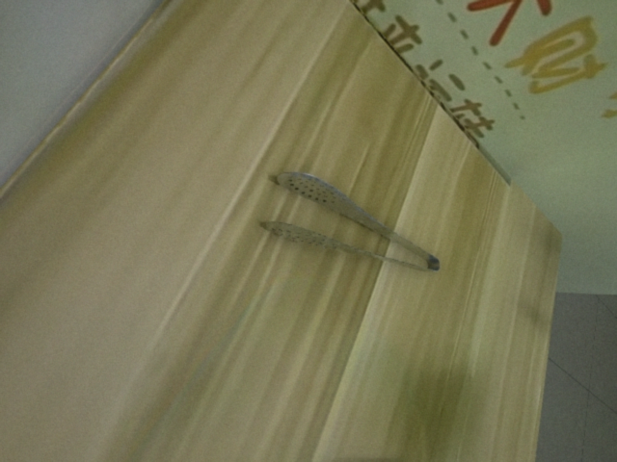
How far off is the spot at pixel (247, 278) from whoever took this picture (centimetres)? 24.4 cm
I'm trying to tell which is farther from the camera, the spot at pixel (332, 448) or the spot at pixel (414, 87). The spot at pixel (414, 87)
Distance of the spot at pixel (19, 221) from the lens (centimetres)? 18.1 cm
what is distance of the spot at pixel (457, 192) to the camera
Give it in centimetres. 38.6 cm
